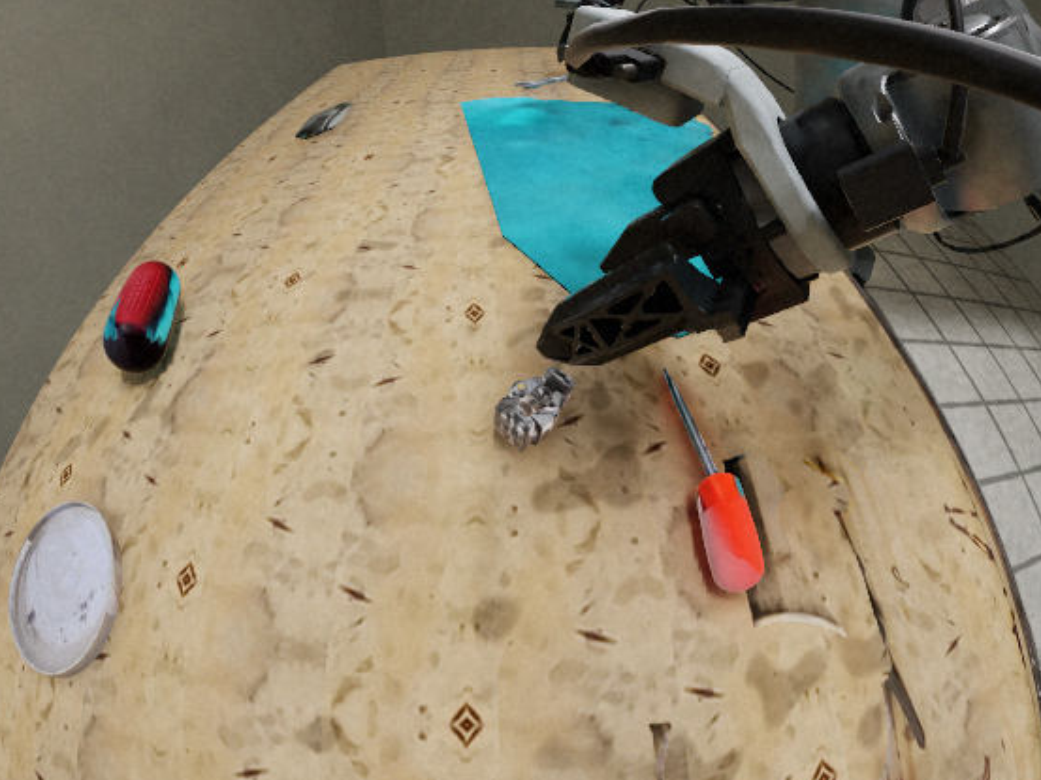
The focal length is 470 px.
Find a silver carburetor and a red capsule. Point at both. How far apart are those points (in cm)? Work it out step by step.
Silver carburetor: pixel (524, 409), depth ≈ 20.6 cm
Red capsule: pixel (149, 321), depth ≈ 24.2 cm
Offset in the image plane ≈ 25.6 cm
Depth offset = 24.2 - 20.6 = 3.6 cm
Distance = sqrt(offset in the image plane^2 + depth offset^2) = sqrt(25.6^2 + 3.6^2) = 25.9 cm
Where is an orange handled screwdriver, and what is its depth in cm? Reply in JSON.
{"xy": [725, 556], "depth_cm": 17.1}
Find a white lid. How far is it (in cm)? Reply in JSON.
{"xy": [48, 605], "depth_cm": 14.2}
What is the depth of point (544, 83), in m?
0.672
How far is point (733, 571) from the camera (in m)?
0.167
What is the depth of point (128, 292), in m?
0.244
